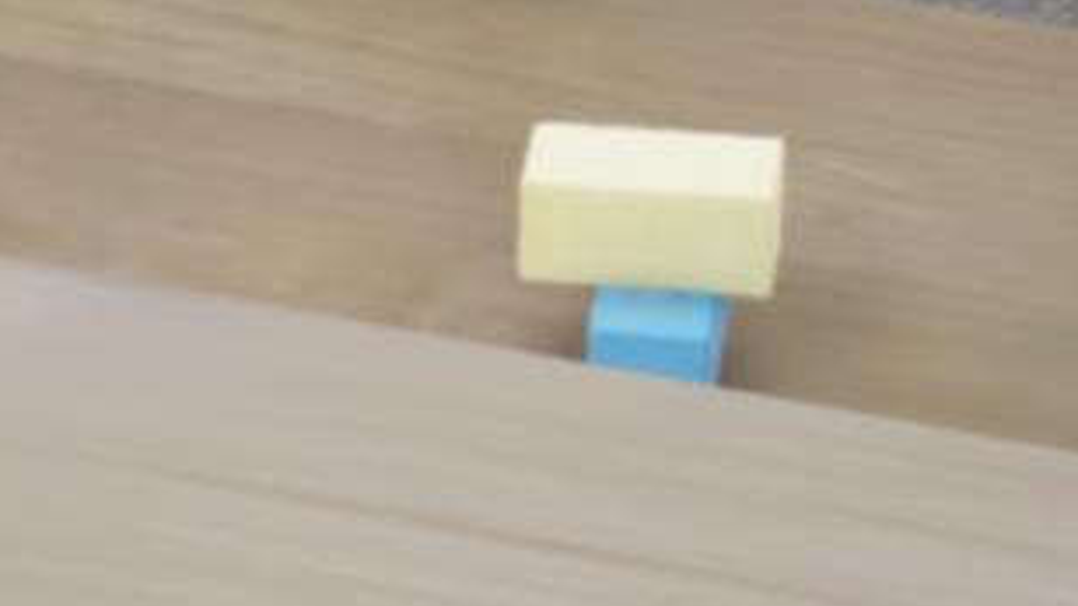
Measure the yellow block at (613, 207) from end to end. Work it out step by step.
True size ≈ 6.2 cm
Edges: (522, 201), (779, 218)
Size in pixels = √((779 − 522)² + (218 − 201)²) = 258 px
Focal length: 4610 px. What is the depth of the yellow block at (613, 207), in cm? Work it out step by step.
Distance = focal length × true size / size in pixels = 4610 × 6.2 / 258 = 110.8 cm
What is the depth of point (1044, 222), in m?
1.209
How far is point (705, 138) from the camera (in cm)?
113.0
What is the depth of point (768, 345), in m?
1.161
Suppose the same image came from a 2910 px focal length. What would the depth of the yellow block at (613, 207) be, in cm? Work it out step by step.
Distance = focal length × true size / size in pixels = 2910 × 6.2 / 258 = 69.9 cm
